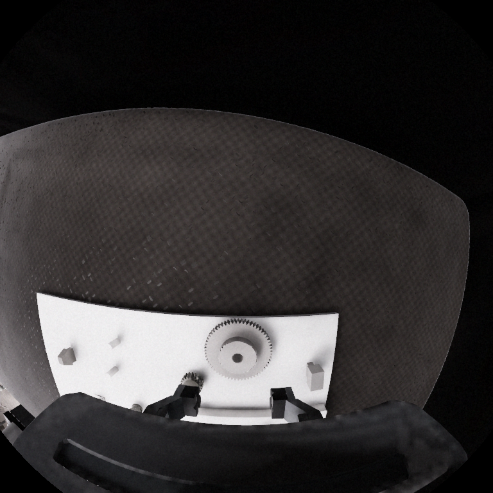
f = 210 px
(1) Determine the vertical component, in the gripper camera image, of the spot at pixel (384, 249)'s offset from the gripper's pointing line. I need it in mm. Return JSON. Use signs: + is down.
Solution: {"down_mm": -106}
(2) Would the grey small upright block located at (70, 356) remain out ahead of the end effector after it moves 24 millimetres forward? Return JSON.
Solution: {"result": true}
(3) Distance and direction, both horizontal and vertical, from the gripper's aim to the spot at pixel (127, 400)? I need it in mm. Return JSON. Use signs: + is left and down.
Solution: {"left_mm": 137, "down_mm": 80}
(4) How far ahead of the fingertips, along the gripper's axis, is the spot at pixel (384, 249)? I need it in mm. Return JSON.
Solution: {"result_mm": 66}
(5) What lateral offset do the fingertips have to make up to be aligned with the grey small upright block located at (70, 356)? I need it in mm. Return JSON. Use signs: + is left.
Solution: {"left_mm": 211}
